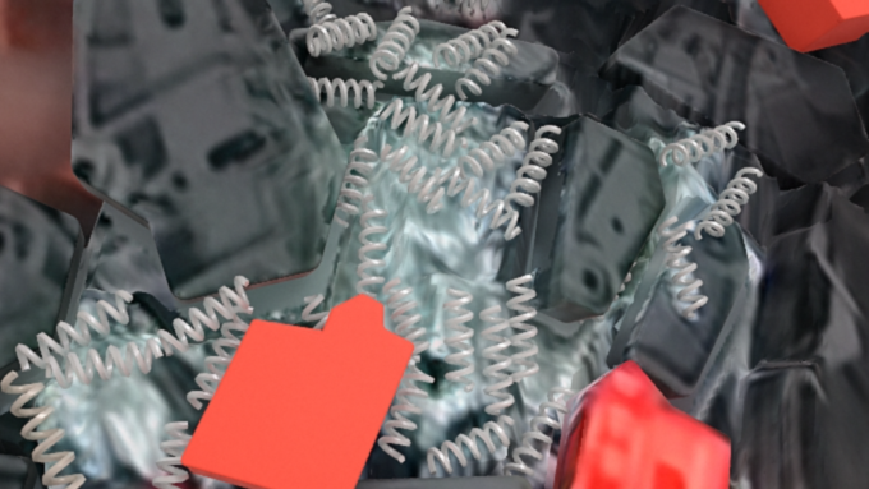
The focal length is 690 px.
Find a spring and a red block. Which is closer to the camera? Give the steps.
Spring: at (446, 119), depth ≈ 16.0 cm
Red block: at (280, 443), depth ≈ 12.2 cm
Depths: 12.2 < 16.0
Closer to the camera: red block
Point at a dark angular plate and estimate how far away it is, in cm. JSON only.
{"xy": [588, 192], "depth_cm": 15.8}
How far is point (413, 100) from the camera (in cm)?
16.1
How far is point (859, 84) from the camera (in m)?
0.218
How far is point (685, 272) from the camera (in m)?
0.166
